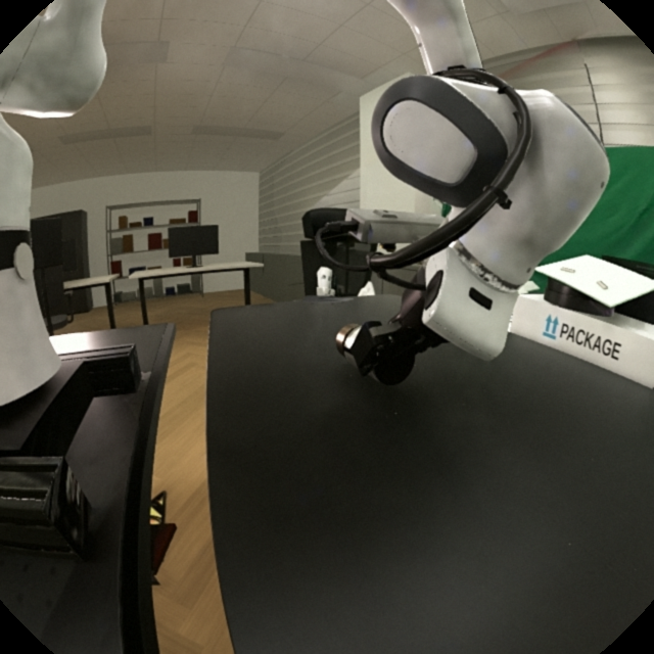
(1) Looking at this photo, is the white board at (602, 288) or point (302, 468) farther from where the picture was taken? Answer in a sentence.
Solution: For the white board at (602, 288) versus point (302, 468), the deeper object is the white board at (602, 288).
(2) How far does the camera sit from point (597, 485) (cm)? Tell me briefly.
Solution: The camera's distance to point (597, 485) comes out to 16.4 cm.
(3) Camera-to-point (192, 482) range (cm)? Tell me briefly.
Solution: The camera is separated from point (192, 482) by 104.6 cm.
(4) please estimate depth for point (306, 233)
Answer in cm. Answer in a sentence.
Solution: As far as I can tell, point (306, 233) is 163.2 cm from the camera.
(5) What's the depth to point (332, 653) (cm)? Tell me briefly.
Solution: Point (332, 653) has a depth from the camera of 8.4 cm.
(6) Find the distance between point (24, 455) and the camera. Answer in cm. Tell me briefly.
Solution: Point (24, 455) sits 11.4 cm from the camera.
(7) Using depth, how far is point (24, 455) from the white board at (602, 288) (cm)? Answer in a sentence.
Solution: The distance of point (24, 455) from the white board at (602, 288) is about 88.0 cm.
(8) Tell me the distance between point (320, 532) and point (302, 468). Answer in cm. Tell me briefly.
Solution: The Euclidean distance from point (320, 532) to point (302, 468) measures 7.3 cm.
